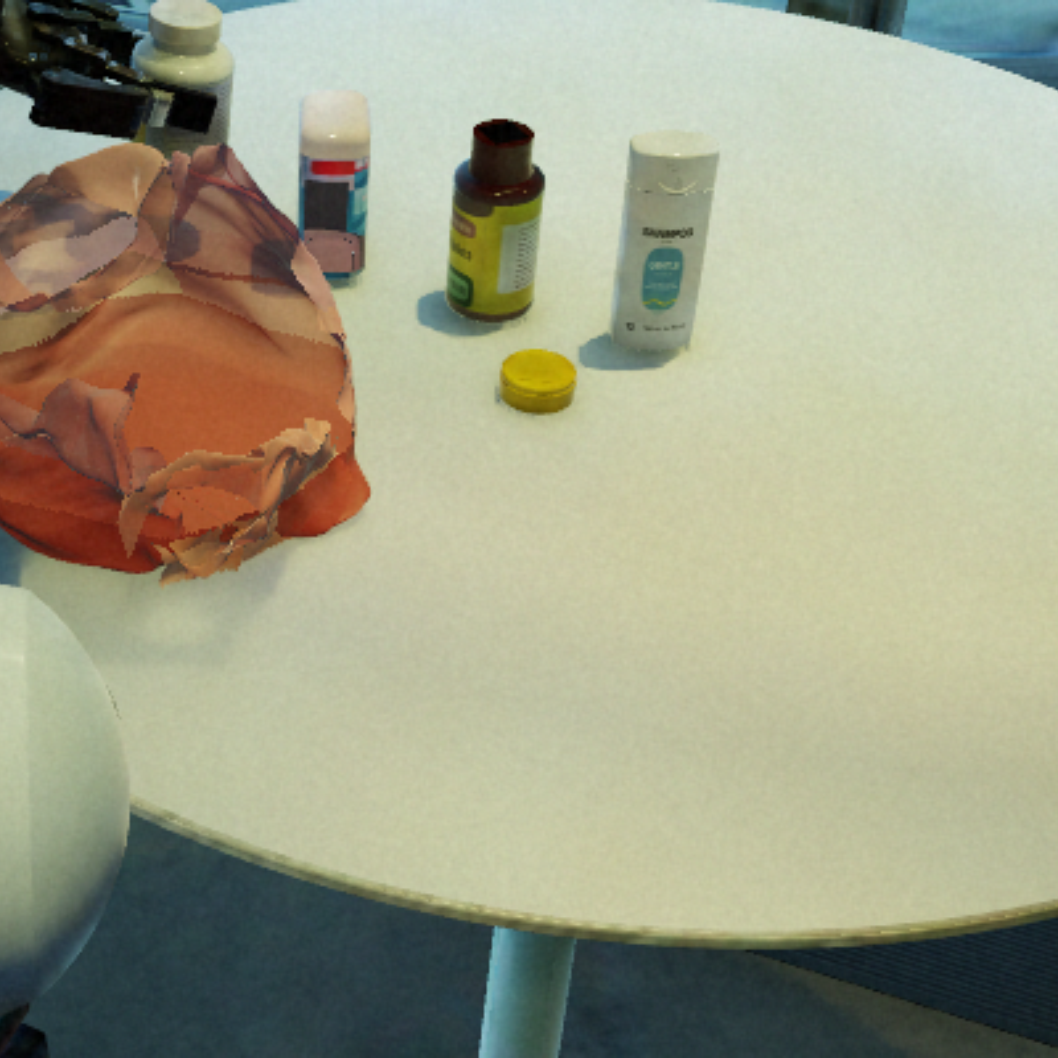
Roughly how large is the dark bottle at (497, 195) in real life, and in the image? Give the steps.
True size: about 11.0 cm
Edge pixels: (488, 322), (503, 119)
Size in the image = sqrt((503 - 488)^2 + (322 - 119)^2) = 204 px
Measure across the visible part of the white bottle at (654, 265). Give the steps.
True size: about 4.7 cm
Edge pixels: (616, 261), (703, 272)
Size in the image = sqrt((703 - 616)^2 + (272 - 261)^2) = 88 px
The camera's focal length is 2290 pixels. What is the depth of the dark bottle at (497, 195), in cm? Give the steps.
Distance = focal length * true size / size in the image = 2290 * 11.0 / 204 = 123.5 cm
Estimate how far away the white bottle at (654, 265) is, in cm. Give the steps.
Distance = focal length * true size / size in the image = 2290 * 4.7 / 88 = 122.3 cm
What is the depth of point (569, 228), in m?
1.35
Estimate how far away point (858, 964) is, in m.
2.31
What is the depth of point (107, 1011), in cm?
221.4
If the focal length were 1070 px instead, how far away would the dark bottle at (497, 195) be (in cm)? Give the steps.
Distance = focal length * true size / size in the image = 1070 * 11.0 / 204 = 57.7 cm
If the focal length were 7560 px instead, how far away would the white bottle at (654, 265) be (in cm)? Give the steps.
Distance = focal length * true size / size in the image = 7560 * 4.7 / 88 = 403.8 cm
